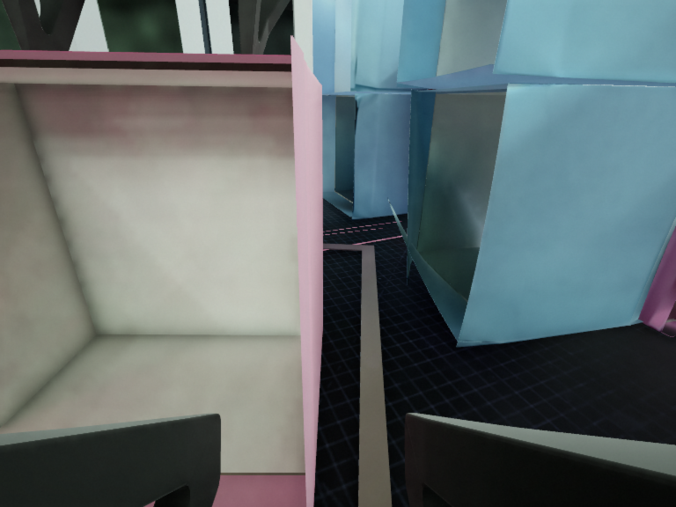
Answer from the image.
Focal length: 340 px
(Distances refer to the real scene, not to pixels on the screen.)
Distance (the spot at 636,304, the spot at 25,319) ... 376 mm
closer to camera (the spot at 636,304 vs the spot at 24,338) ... The spot at 24,338
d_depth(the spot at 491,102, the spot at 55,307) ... 116 mm
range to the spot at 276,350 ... 215 mm
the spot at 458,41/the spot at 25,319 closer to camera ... The spot at 25,319
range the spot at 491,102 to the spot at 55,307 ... 363 mm
